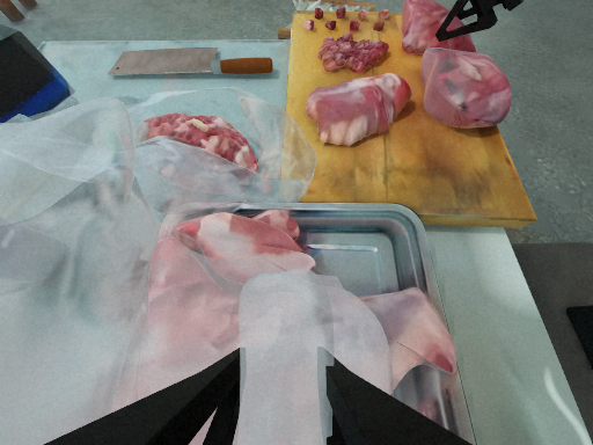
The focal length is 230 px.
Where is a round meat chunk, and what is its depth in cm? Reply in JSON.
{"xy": [478, 87], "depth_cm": 31.4}
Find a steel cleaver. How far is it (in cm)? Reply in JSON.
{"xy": [204, 56], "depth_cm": 44.9}
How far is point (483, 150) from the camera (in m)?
0.331
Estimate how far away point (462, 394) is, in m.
0.203
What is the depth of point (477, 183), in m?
0.308
